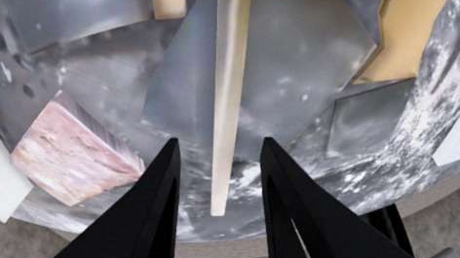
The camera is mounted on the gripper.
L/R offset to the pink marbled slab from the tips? Left 8.8 cm
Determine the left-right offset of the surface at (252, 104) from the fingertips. Right 1.3 cm
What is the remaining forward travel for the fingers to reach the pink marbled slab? 0.8 cm
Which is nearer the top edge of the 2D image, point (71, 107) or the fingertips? Point (71, 107)
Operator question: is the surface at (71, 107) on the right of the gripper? Nope
